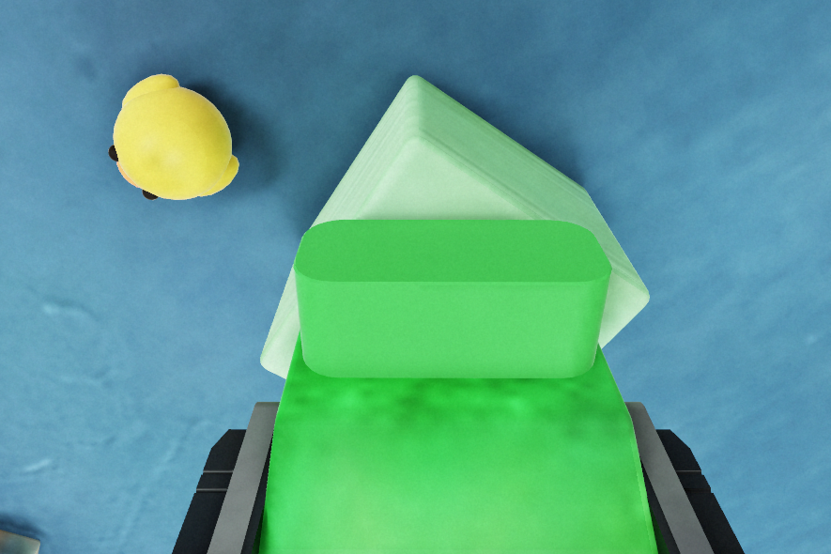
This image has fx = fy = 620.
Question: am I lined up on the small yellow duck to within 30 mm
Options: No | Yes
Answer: No

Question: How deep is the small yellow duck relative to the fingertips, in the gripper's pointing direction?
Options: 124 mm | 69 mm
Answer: 69 mm

